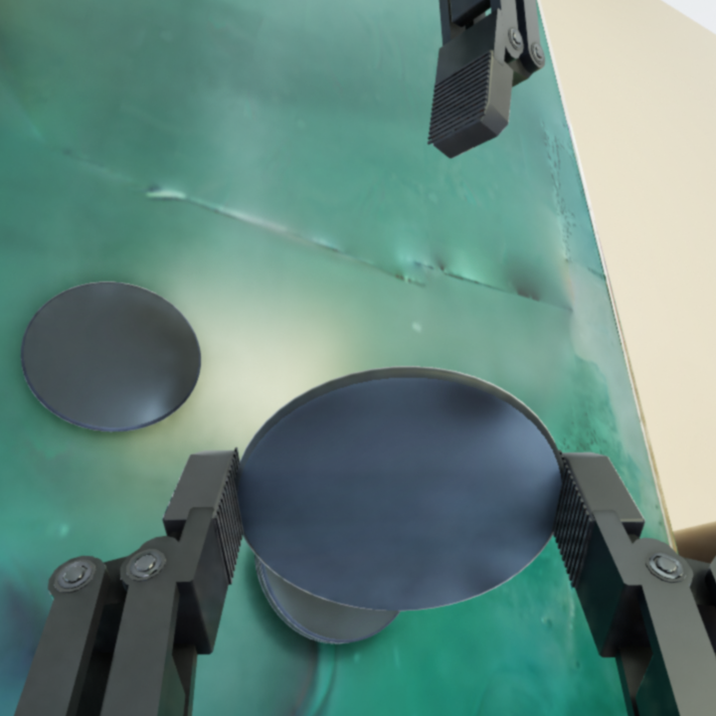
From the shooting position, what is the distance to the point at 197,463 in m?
0.103

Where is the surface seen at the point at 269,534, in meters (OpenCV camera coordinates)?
(-0.017, 0.035, 0.113)

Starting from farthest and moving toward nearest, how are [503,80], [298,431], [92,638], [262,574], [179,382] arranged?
[179,382] > [262,574] > [503,80] > [298,431] > [92,638]

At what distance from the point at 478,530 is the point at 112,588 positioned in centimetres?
6.6

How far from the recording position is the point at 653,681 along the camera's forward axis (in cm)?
7.6

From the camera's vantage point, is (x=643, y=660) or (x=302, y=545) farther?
(x=302, y=545)

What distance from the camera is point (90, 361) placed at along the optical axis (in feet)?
0.703

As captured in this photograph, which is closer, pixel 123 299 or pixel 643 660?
pixel 643 660

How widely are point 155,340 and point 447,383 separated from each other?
16.5cm

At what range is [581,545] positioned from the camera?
0.316 feet

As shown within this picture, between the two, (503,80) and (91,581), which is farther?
(503,80)

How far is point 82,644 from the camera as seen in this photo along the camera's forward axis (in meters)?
0.074

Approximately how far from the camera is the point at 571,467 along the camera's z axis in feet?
0.337

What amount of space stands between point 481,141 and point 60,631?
0.407ft

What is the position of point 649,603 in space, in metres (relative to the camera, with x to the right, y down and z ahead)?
(0.041, 0.034, 0.079)

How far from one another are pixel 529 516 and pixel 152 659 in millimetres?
71

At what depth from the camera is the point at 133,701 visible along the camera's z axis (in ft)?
0.224

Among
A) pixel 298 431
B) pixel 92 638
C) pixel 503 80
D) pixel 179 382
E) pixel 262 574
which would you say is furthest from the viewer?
pixel 179 382

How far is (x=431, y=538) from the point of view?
0.374 ft

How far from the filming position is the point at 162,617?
78 millimetres

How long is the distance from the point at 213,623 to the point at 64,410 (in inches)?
5.44

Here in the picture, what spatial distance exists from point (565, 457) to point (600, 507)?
0.013 m

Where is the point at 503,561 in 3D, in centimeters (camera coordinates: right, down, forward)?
(3.0, 4.2, 11.7)
